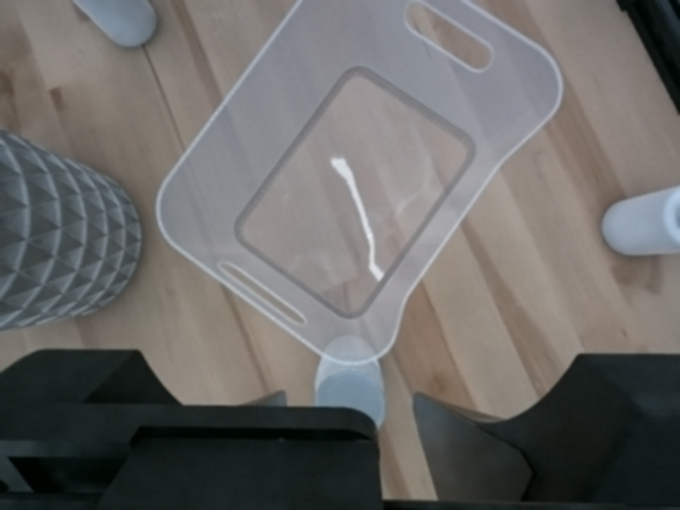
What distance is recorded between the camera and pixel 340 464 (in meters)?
0.032

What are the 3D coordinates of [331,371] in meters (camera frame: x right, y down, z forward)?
(-0.005, 0.063, 0.156)

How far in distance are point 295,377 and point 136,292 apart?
0.470ft

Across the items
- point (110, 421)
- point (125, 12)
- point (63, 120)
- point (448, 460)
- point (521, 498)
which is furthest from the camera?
point (63, 120)

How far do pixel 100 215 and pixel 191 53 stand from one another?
0.153 m

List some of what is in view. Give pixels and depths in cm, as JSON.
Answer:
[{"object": "clear plastic basket", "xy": [283, 189], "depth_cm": 22.7}]

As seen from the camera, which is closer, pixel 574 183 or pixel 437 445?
pixel 437 445

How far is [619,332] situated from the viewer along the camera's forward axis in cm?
21.7

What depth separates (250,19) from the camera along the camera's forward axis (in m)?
0.238

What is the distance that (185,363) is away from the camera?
0.224 m

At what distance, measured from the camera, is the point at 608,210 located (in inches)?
8.62

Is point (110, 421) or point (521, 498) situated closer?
point (110, 421)

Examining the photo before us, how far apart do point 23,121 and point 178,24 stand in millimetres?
152

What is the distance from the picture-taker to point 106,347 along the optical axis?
22.6 cm

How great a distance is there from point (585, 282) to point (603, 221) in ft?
0.160

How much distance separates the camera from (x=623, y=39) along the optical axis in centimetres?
22.9

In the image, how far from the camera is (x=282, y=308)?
225mm

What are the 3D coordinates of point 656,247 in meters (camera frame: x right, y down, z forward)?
(0.210, -0.005, 0.190)
